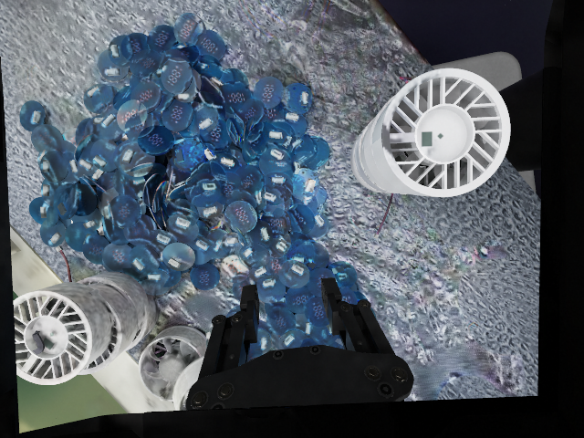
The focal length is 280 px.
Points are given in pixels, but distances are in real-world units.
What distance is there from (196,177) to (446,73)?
0.216m

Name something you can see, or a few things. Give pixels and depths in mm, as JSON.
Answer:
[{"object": "white fan housings", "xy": [369, 134], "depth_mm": 203}, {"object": "fan housing", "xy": [434, 100], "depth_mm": 182}]

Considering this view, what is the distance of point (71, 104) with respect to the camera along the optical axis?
30.9cm

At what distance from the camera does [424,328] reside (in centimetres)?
31.4

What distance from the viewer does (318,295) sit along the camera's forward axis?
0.304m

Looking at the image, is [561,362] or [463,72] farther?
[463,72]

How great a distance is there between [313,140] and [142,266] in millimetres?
227

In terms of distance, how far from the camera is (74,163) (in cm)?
29.3

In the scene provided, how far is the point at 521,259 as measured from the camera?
302 mm

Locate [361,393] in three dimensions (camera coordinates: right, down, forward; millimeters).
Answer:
(27, 66, 106)

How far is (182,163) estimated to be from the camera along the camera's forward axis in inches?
10.84

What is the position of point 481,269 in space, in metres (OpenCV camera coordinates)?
(0.208, 0.056, 0.305)

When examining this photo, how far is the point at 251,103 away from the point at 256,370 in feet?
0.831

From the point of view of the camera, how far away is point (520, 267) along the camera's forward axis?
0.303 meters

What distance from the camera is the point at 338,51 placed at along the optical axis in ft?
0.959

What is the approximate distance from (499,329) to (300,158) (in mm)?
292

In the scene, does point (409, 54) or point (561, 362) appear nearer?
point (561, 362)
